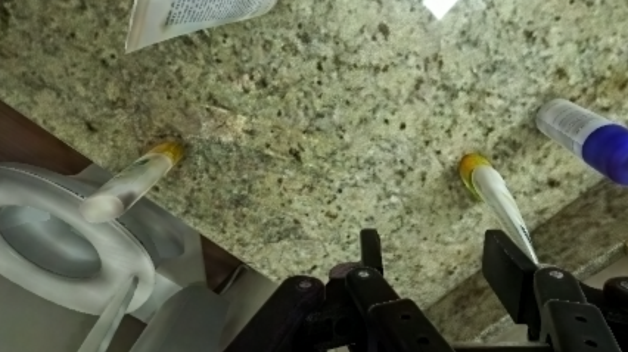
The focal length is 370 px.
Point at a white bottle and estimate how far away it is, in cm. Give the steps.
Position in the image: (105, 198)
Edge pixels: (85, 220), (168, 156)
Size in pixels = √((168 − 85)² + (220 − 156)²) = 105 px
True size ≈ 8.9 cm
Depth = focal length × true size / size in pixels = 370 × 8.9 / 105 = 31.4 cm
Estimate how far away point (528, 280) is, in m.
0.127
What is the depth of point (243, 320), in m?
1.050
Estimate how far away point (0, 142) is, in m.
1.333
